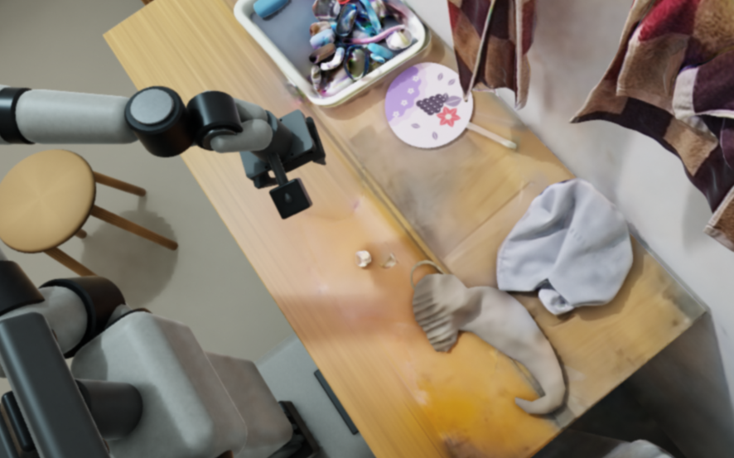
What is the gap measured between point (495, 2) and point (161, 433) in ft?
2.019

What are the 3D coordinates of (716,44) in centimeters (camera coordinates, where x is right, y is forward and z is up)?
(27.3, 42.1, 14.5)

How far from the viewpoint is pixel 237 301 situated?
1854 mm

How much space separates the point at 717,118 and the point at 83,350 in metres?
0.692

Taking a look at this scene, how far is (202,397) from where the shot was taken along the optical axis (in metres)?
0.631

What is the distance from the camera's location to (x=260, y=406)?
2.900 ft

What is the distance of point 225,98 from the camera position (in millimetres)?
657

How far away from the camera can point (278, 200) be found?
71.1 cm

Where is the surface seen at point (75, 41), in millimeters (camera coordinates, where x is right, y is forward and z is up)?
(-1213, 2331, 781)

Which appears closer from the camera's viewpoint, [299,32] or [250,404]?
[250,404]

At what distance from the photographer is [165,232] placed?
1.982 meters

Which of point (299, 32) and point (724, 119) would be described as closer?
point (724, 119)

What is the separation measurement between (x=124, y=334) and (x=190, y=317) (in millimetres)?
1281

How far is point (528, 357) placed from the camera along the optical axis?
864 millimetres

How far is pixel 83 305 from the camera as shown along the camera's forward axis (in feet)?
2.150

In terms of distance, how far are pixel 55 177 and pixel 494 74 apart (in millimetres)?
1365

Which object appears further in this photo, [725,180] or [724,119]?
[725,180]
